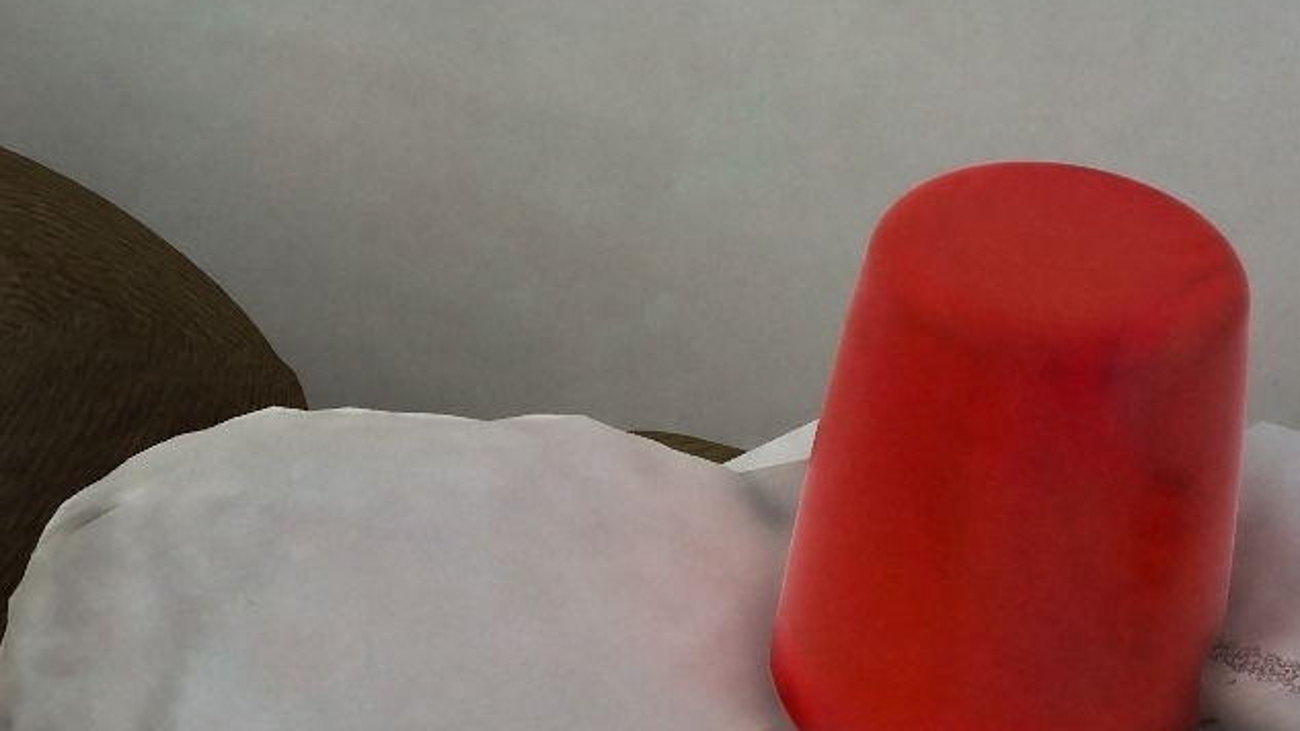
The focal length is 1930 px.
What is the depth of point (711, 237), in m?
0.57
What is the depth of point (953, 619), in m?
0.28
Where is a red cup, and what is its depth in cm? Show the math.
Position in the image: (1034, 578)
Edge pixels: (811, 448), (1233, 537)
Span in the image = √((1233 − 811)² + (537 − 448)²) = 431 px
Real span ≈ 6.4 cm
Depth = focal length × real span ÷ span in the image = 1930 × 6.4 ÷ 431 = 28.7 cm
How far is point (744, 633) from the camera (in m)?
0.33
